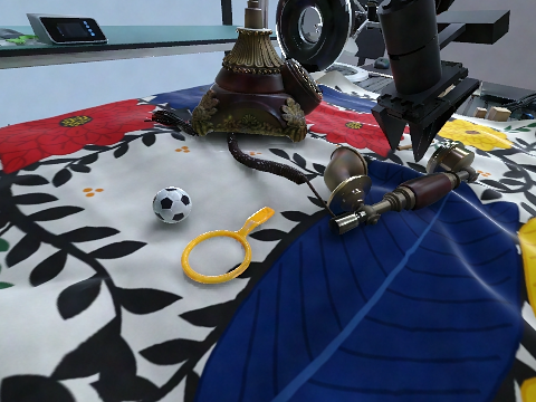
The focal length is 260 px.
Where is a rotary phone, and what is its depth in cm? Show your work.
Pixel: (230, 106)
Endpoints: (222, 64), (313, 110)
Apparent size = sqrt((313 - 222)**2 + (110 - 64)**2) = 102 px
True size ~ 16.3 cm
Depth = focal length * true size / apparent size = 260 * 16.3 / 102 = 41.5 cm
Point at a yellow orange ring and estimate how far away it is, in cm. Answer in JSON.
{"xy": [260, 214], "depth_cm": 28.2}
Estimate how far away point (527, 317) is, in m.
0.21
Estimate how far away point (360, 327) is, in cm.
19.2
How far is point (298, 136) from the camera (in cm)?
42.1
